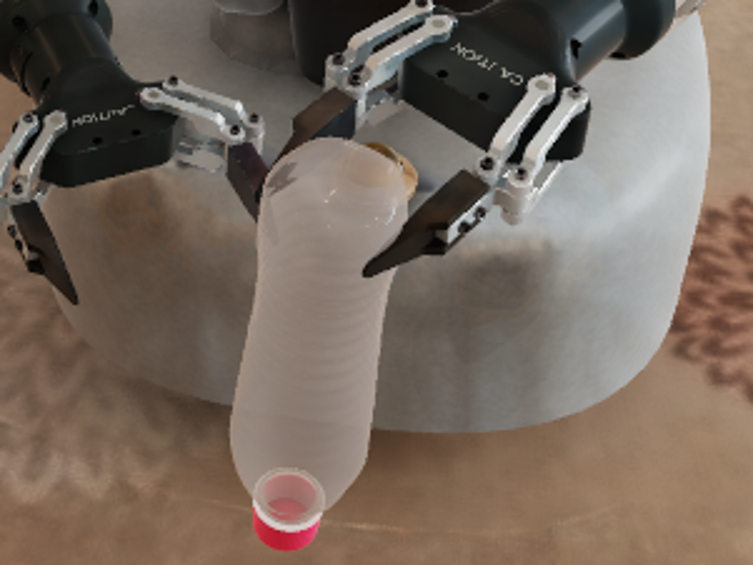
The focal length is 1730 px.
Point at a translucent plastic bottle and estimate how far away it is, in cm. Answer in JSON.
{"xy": [291, 408], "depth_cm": 69.7}
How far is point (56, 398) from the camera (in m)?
1.361
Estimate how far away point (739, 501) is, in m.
1.270
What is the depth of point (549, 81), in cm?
68.8
